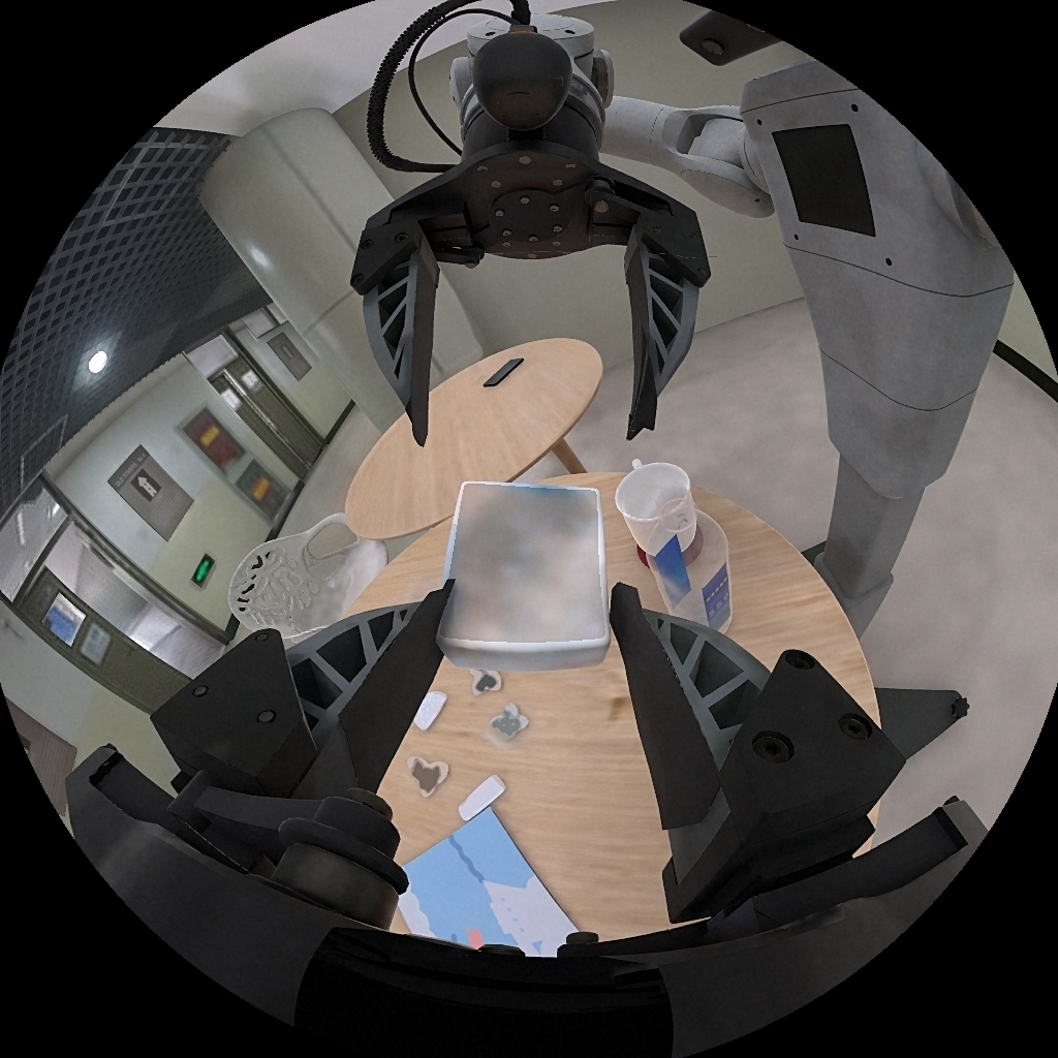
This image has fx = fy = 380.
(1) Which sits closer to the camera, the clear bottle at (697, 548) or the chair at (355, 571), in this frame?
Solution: The clear bottle.
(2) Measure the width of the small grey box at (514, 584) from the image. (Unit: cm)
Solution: 5.0 cm.
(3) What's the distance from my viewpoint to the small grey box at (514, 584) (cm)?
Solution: 11.3 cm.
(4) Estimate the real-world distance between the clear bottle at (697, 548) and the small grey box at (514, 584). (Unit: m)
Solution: 0.198 m.
